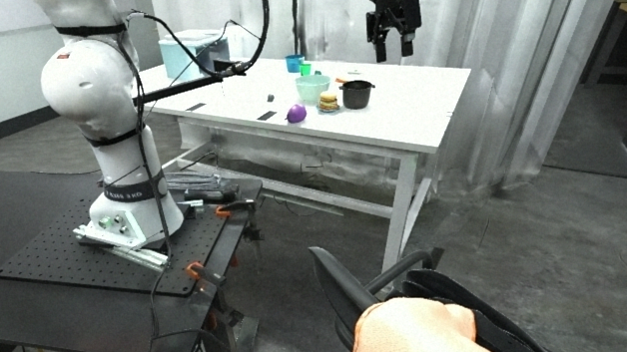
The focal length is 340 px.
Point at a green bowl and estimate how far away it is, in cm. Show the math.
Pixel: (313, 86)
Endpoints: (295, 88), (329, 88)
Span in pixels = 329 - 295 = 34 px
Actual span ≈ 13.8 cm
Distance = focal length × actual span / span in pixels = 340 × 13.8 / 34 = 138.0 cm
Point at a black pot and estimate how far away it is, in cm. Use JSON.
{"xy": [350, 97], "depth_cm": 127.3}
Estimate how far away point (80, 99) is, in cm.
48.7
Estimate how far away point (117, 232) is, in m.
0.737
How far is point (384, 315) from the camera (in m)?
0.327
